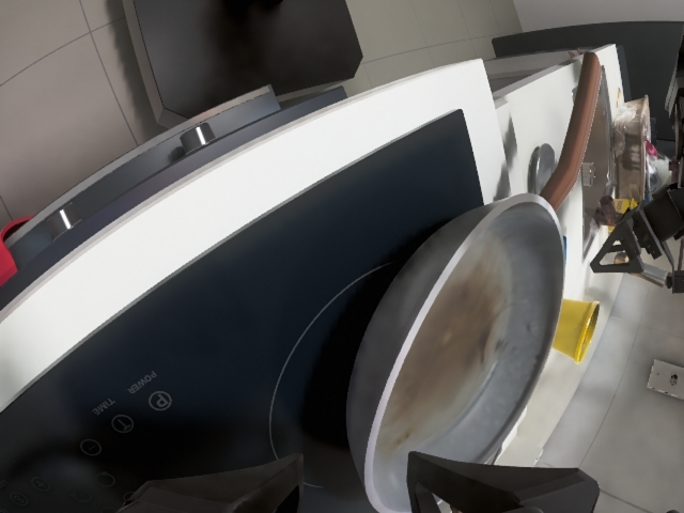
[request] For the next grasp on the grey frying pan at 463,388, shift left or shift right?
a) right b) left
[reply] a)
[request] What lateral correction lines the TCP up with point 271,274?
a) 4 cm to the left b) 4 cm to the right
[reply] a)
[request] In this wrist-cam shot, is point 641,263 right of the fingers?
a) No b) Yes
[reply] b)
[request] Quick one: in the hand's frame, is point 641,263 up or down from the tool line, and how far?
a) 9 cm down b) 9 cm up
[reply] b)
